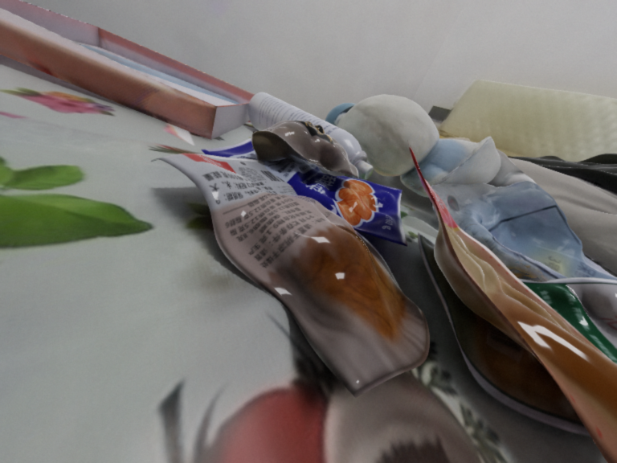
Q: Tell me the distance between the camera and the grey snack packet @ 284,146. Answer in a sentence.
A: It's about 139 mm away.
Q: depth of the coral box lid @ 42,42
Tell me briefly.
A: About 154 mm.
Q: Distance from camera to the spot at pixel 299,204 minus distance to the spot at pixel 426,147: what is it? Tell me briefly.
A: Close to -110 mm.
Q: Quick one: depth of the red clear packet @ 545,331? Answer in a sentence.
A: I'd say 67 mm.
